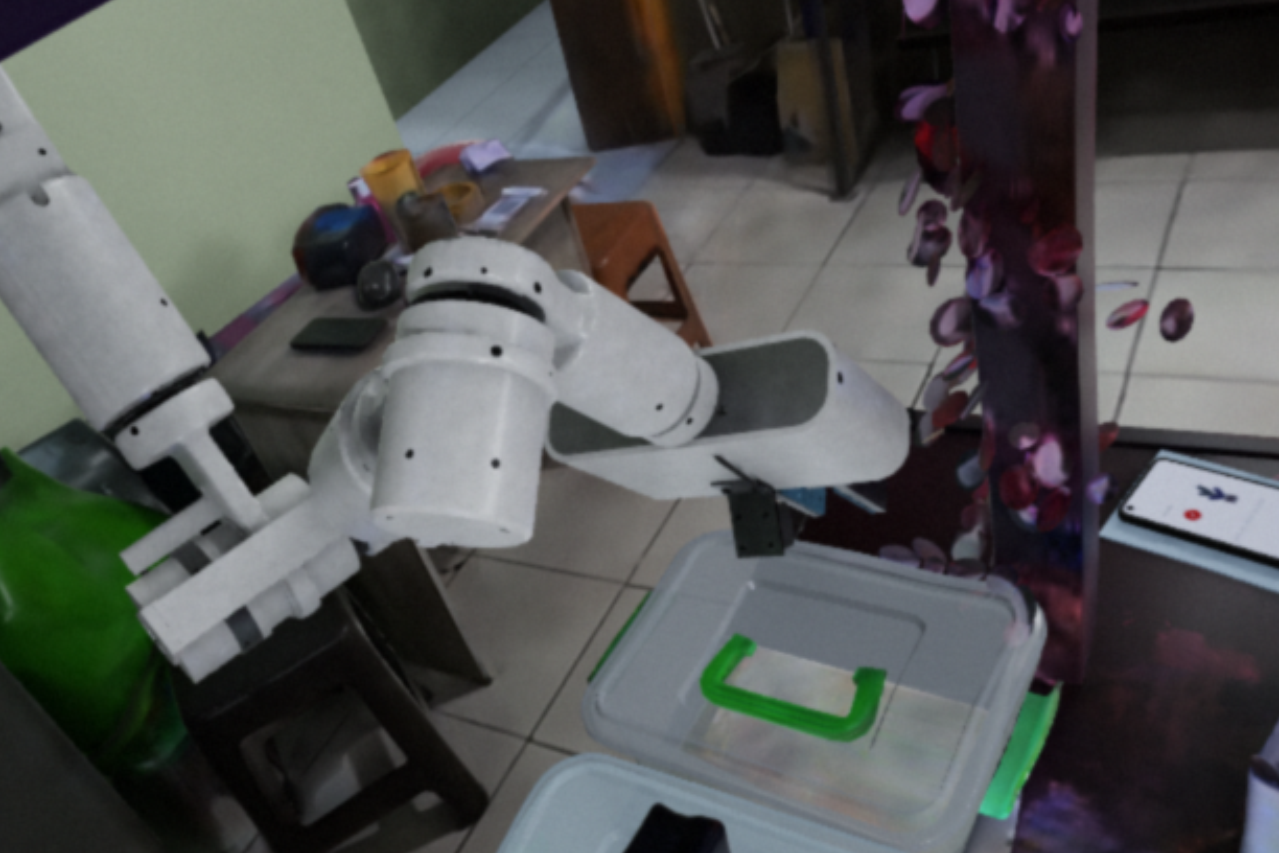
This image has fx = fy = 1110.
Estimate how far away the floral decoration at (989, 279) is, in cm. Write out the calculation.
Physical size ≈ 5.9 cm
Opposite edges: (966, 219), (1009, 328)
Apparent size = sqrt((1009 - 966)^2 + (328 - 219)^2) = 117 px
Depth = focal length * physical size / apparent size = 1110 * 5.9 / 117 = 56.0 cm
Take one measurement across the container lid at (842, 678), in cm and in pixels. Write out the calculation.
Physical size ≈ 23.9 cm
Opposite edges: (642, 606), (1000, 736)
Apparent size = sqrt((1000 - 642)^2 + (736 - 606)^2) = 381 px
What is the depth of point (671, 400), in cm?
48.3
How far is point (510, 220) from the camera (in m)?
2.02
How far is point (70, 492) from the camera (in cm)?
187.7
